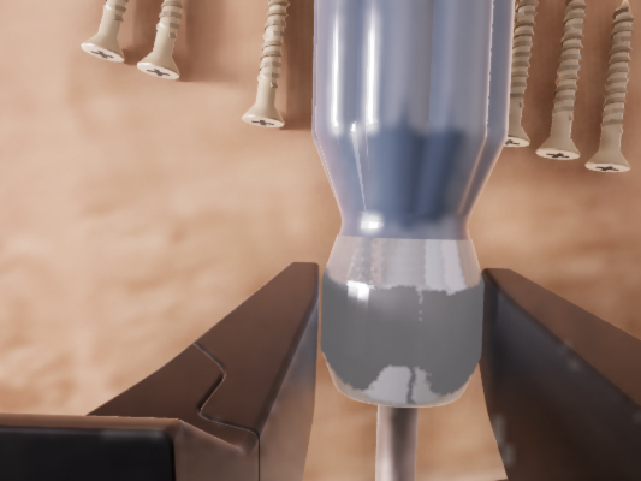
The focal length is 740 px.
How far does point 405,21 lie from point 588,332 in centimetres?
4.2

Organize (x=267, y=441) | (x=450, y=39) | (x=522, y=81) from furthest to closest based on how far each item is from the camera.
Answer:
(x=522, y=81), (x=450, y=39), (x=267, y=441)

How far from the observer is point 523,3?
4.89 inches

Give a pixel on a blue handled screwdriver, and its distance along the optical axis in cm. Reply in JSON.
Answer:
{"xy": [393, 286], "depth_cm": 9.4}

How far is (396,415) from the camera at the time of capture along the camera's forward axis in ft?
0.337

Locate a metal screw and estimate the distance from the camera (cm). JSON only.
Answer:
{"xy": [116, 11], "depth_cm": 12.1}

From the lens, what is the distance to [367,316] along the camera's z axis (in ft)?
0.312

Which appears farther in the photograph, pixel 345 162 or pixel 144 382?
pixel 345 162

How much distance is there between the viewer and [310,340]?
0.089m

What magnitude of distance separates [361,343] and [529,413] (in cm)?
2.2

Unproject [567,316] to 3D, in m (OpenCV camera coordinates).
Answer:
(0.029, 0.009, 0.087)

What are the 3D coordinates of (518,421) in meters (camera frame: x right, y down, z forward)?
(0.024, 0.022, 0.091)

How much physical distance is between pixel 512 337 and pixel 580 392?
17mm

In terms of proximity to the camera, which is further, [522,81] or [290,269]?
[522,81]

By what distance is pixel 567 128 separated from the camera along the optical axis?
123mm

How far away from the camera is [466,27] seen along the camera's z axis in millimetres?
91

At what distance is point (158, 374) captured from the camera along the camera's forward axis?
0.068m

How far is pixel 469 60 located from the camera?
91mm

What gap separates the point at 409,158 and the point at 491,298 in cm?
2.4
